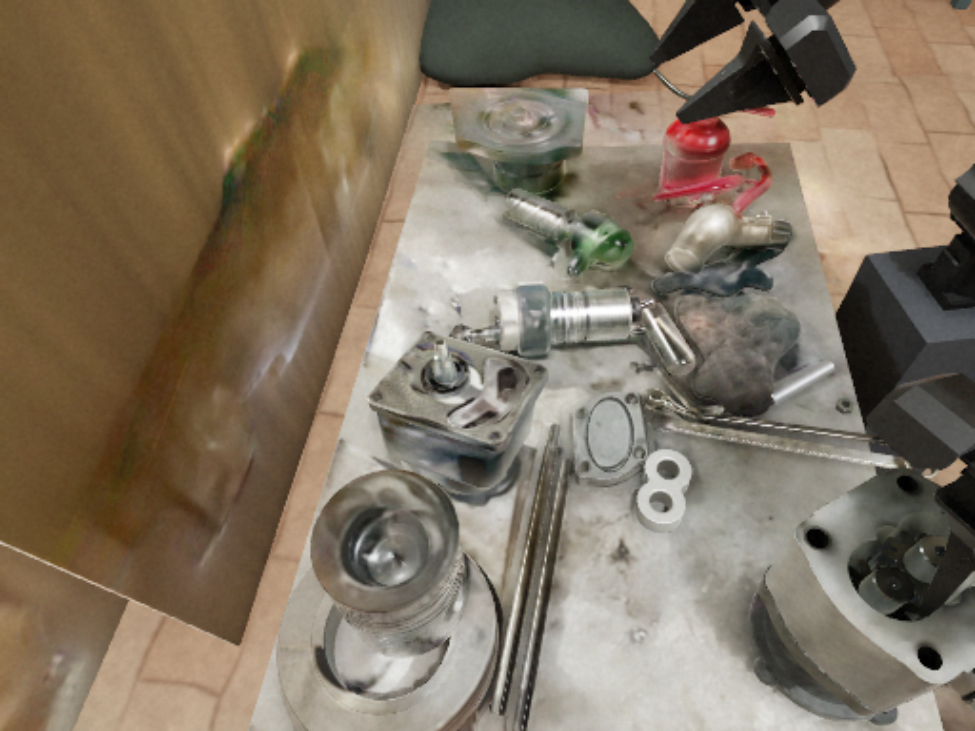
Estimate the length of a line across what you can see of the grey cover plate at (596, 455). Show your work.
True span ≈ 6.9 cm
Edges: (573, 439), (646, 439)
Span in pixels = 646 − 573 = 73 px
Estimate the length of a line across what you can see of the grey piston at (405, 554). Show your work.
True span ≈ 9.2 cm
Edges: (335, 605), (458, 517)
Span in pixels = √((458 − 335)² + (605 − 517)²) = 151 px
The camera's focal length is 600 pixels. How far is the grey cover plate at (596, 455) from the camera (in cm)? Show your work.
Depth = focal length × true span ÷ span in pixels = 600 × 6.9 ÷ 73 = 56.7 cm
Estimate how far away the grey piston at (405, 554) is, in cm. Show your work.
Depth = focal length × true span ÷ span in pixels = 600 × 9.2 ÷ 151 = 36.6 cm
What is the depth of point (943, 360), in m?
0.66
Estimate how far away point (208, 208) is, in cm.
63.5
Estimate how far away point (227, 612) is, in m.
0.74
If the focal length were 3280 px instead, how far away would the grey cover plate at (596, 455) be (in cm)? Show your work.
Depth = focal length × true span ÷ span in pixels = 3280 × 6.9 ÷ 73 = 310.0 cm
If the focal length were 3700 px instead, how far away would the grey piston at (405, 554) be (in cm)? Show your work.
Depth = focal length × true span ÷ span in pixels = 3700 × 9.2 ÷ 151 = 225.4 cm
